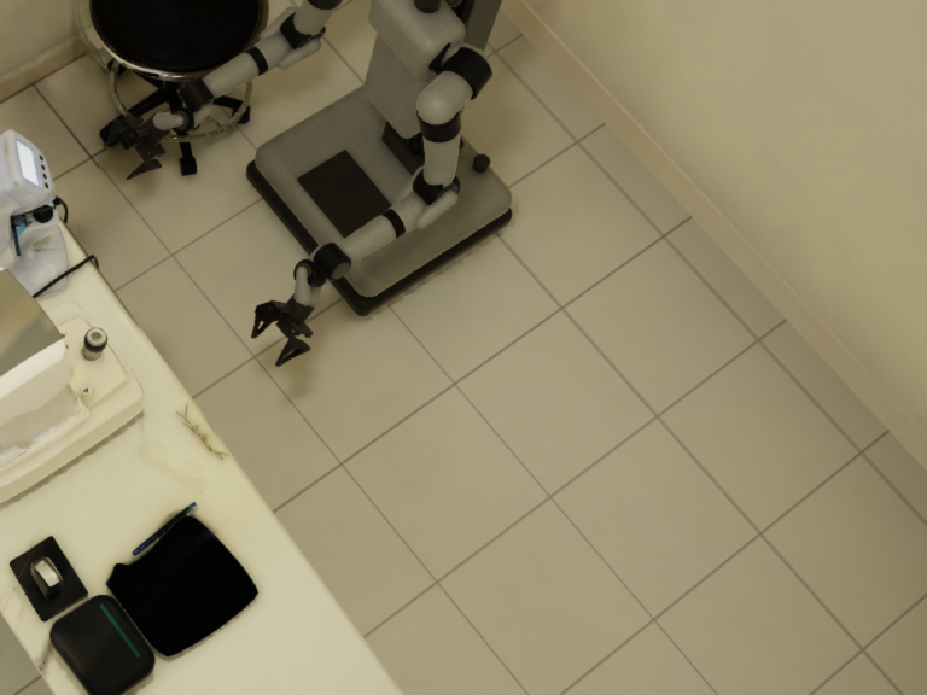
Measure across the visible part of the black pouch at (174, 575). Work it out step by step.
Real size ~ 18.8 cm
Edges: (153, 546), (214, 630)
Size in pixels = sqrt((214 - 153)**2 + (630 - 546)**2) = 104 px
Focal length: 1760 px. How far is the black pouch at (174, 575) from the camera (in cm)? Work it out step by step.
Depth = focal length * real size / size in pixels = 1760 * 18.8 / 104 = 318.2 cm
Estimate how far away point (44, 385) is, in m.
2.844
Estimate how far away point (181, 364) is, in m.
4.206
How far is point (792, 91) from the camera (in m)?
3.951
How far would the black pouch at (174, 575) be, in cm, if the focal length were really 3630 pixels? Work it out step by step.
Depth = focal length * real size / size in pixels = 3630 * 18.8 / 104 = 656.2 cm
